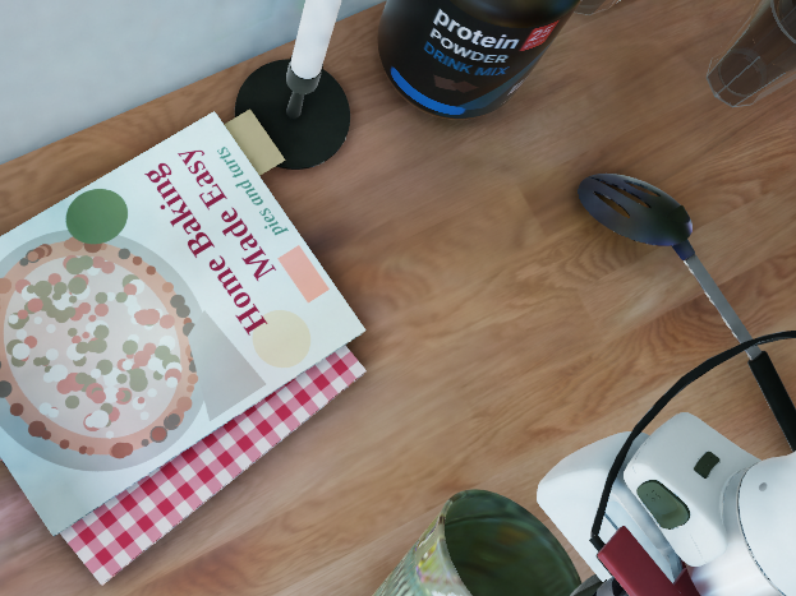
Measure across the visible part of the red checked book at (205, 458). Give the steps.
Real span ≈ 25.6 cm
Opposite edges: (80, 559), (346, 347)
Apparent span = √((346 - 80)² + (559 - 347)²) = 340 px
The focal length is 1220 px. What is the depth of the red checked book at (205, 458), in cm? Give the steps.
Depth = focal length · real span / apparent span = 1220 · 25.6 / 340 = 91.9 cm
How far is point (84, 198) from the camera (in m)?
0.927
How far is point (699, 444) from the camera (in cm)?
69.3
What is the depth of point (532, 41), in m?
0.870
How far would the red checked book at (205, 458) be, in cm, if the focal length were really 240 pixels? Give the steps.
Depth = focal length · real span / apparent span = 240 · 25.6 / 340 = 18.1 cm
